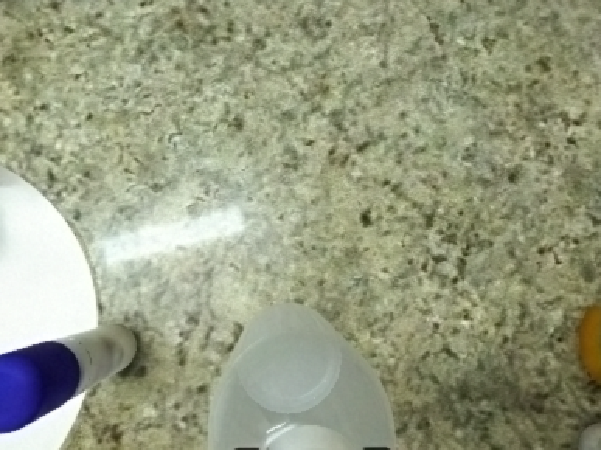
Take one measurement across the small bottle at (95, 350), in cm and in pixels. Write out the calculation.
Physical size: about 3.4 cm
Endpoints: (88, 329), (105, 378)
Apparent size = sqrt((105 - 88)^2 + (378 - 329)^2) = 52 px
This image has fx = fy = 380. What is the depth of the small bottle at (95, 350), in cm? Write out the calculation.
Distance from the camera = focal length * physical size / apparent size = 380 * 3.4 / 52 = 24.8 cm
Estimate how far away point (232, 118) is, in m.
0.32
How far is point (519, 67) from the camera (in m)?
0.32
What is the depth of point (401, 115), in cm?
31.7
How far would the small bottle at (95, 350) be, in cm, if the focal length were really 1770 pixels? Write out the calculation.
Distance from the camera = focal length * physical size / apparent size = 1770 * 3.4 / 52 = 115.7 cm
